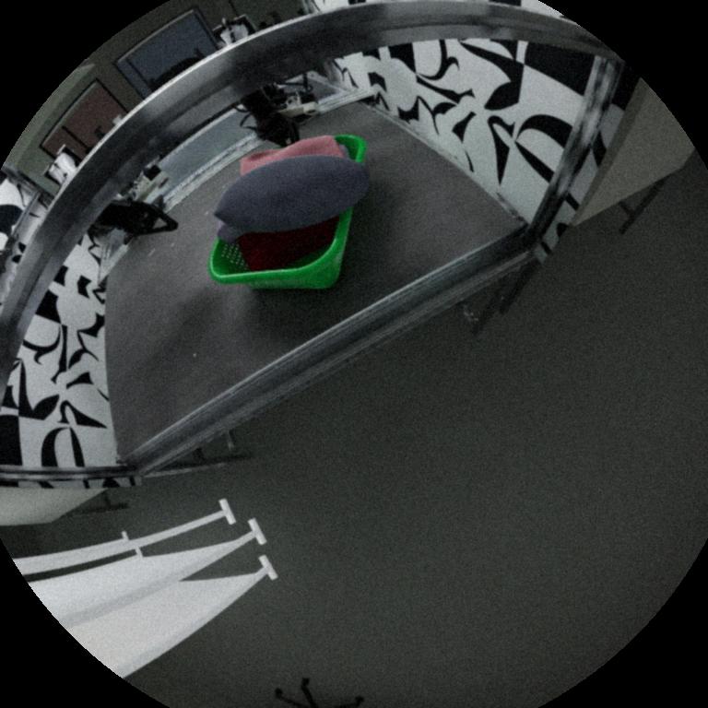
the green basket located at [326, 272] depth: 42.4 cm
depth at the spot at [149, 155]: 8.6 cm
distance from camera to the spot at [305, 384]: 55.8 cm
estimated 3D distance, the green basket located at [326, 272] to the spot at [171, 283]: 47.1 cm
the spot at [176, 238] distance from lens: 64.0 cm
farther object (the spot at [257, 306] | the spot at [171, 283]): the spot at [171, 283]
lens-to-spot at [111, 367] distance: 59.4 cm
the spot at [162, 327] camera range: 56.3 cm
